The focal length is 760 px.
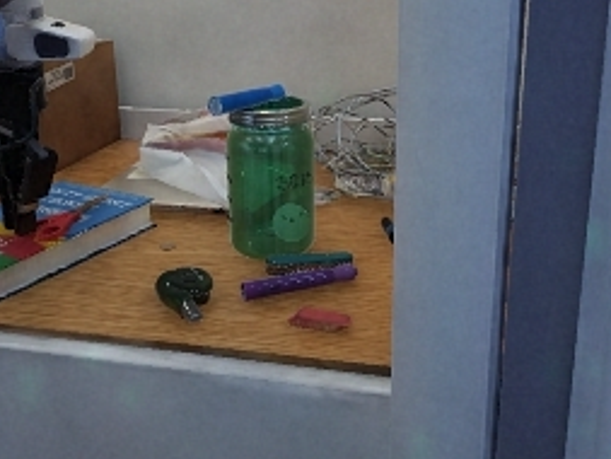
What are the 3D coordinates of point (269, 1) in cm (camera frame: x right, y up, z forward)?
(-5.7, 35.7, 115.7)

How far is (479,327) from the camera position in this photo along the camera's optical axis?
453 mm

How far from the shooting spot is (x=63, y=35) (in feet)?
2.292

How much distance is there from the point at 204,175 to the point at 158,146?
0.360 feet

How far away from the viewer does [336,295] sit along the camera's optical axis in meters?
0.749

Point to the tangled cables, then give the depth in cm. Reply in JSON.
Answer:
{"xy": [356, 163], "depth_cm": 103.9}

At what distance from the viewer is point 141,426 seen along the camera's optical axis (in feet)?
2.274

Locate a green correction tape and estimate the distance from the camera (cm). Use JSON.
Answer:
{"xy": [196, 283], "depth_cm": 73.4}

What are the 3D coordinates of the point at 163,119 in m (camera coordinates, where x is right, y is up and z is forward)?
(-0.237, 0.184, 1.259)

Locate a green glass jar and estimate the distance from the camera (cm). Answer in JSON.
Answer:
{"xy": [259, 216], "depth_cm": 79.4}

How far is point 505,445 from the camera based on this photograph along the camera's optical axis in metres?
0.492

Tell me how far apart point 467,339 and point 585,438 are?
9.0 cm

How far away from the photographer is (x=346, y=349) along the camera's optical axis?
25.94 inches

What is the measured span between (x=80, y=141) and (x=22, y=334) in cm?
51.8

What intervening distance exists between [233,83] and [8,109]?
1.782ft

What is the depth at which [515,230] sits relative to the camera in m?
0.439

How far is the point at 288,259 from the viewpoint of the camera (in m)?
0.791
